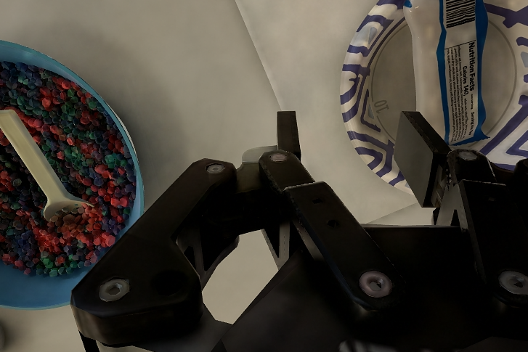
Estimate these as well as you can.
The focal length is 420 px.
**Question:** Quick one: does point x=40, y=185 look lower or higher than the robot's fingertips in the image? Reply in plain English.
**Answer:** Point x=40, y=185 is lower in the image.

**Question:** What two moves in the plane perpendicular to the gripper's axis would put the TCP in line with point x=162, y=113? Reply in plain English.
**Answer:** The sideways and vertical offset from the gripper's axis to point x=162, y=113 is 10.9 cm left and 4.7 cm down.

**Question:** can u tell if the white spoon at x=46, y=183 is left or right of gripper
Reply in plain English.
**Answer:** Hmm, left.

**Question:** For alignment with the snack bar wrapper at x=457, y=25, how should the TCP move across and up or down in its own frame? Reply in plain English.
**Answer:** To center the snack bar wrapper at x=457, y=25 on the tool axis, the gripper moves 8.2 cm right and 2.2 cm up.

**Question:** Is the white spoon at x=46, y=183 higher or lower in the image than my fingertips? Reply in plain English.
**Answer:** In the image, the white spoon at x=46, y=183 appears lower than the fingertips.

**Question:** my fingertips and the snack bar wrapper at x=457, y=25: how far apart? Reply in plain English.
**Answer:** The gap is 13.0 cm.

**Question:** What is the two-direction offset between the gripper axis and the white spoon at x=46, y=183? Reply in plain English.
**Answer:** The alignment correction needed for the white spoon at x=46, y=183 in the tool frame is 16.3 cm left and 5.9 cm down.

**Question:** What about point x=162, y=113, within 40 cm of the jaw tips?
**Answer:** yes

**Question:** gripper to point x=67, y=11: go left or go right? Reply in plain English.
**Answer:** Looks like left.

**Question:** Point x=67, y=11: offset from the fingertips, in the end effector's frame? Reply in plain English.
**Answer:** Using the gripper's own axes, the move from the fingertips to point x=67, y=11 is 16.9 cm left, 2.1 cm up and 15.6 cm forward.

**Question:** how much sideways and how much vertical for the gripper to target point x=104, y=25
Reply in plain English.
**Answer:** Move the gripper 14.4 cm left and 1.2 cm up.

